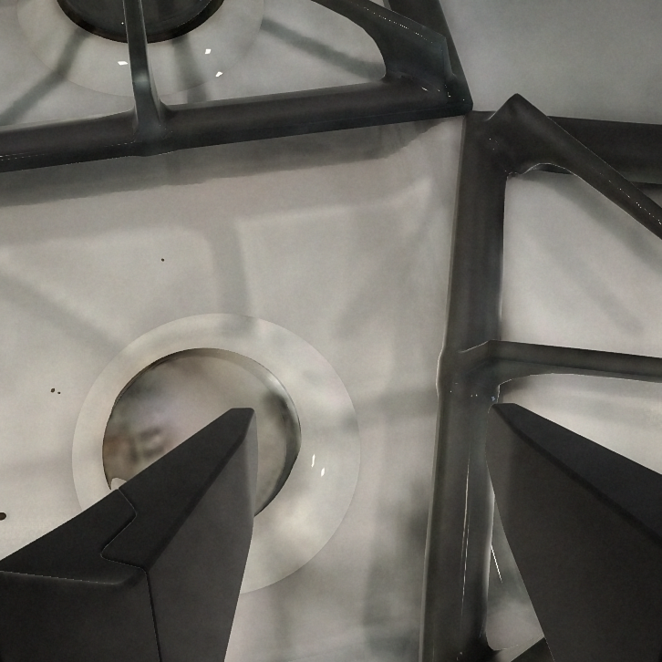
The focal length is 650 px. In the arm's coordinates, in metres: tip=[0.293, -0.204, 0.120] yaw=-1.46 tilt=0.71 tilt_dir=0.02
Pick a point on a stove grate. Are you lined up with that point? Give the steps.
Stove grate: at (458, 450)
Spot straight below the gripper: (319, 500)
Offset right in the picture ≈ 0.045 m
Offset up in the picture ≈ 0.014 m
Picture right, in the arm's axes = (cos(yaw), sin(yaw)) = (cos(-1.46), sin(-1.46)) = (0.111, -0.994)
Picture up, in the arm's axes = (-sin(yaw), cos(yaw)) = (0.994, 0.111)
Move = offset right × picture right + offset up × picture up = 0.045 × (0.111, -0.994) + 0.014 × (0.994, 0.111) = (0.019, -0.043) m
New position = tip + move = (0.293, -0.204) + (0.019, -0.043) = (0.312, -0.247) m
Length of the move = √(0.019² + (-0.043)²) = 0.047 m
Lined up (within 0.02 m)? 0.047 ≥ 0.02, so no
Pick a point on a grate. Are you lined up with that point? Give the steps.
Grate: at (425, 74)
Spot straight below the gripper: (319, 500)
Offset right in the picture ≈ 0.043 m
Offset up in the picture ≈ 0.166 m
Picture right, in the arm's axes = (cos(yaw), sin(yaw)) = (cos(-1.46), sin(-1.46)) = (0.111, -0.994)
Picture up, in the arm's axes = (-sin(yaw), cos(yaw)) = (0.994, 0.111)
Move = offset right × picture right + offset up × picture up = 0.043 × (0.111, -0.994) + 0.166 × (0.994, 0.111) = (0.170, -0.024) m
New position = tip + move = (0.293, -0.204) + (0.170, -0.024) = (0.463, -0.228) m
Length of the move = √(0.170² + (-0.024)²) = 0.172 m
Lined up (within 0.02 m)? 0.172 ≥ 0.02, so no
